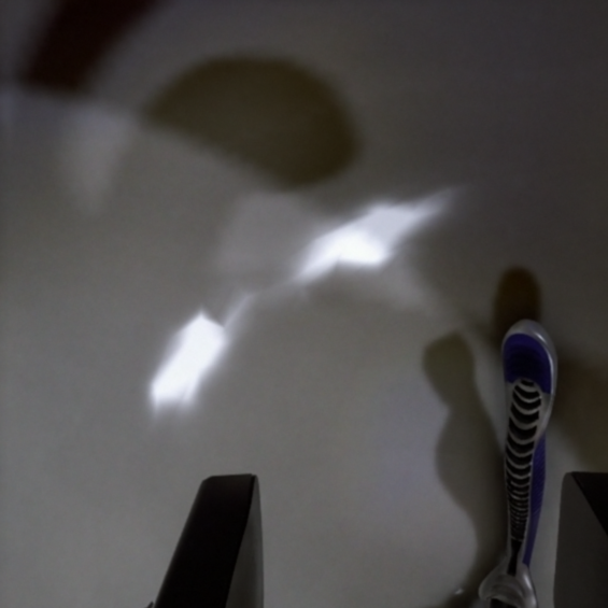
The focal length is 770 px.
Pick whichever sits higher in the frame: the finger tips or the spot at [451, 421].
the spot at [451, 421]
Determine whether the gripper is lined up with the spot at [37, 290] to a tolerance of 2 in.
no
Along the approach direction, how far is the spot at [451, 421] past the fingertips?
5.7 in
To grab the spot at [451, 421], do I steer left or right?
right
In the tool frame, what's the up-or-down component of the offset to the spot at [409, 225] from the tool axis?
1.0 in up
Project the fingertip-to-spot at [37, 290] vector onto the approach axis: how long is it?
4.0 in
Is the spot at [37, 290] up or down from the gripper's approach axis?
up
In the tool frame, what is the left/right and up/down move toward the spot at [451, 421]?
1.1 in to the right, 1.6 in down
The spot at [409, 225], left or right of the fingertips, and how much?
0.4 in to the right
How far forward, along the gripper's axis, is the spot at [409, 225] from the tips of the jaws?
4.7 in
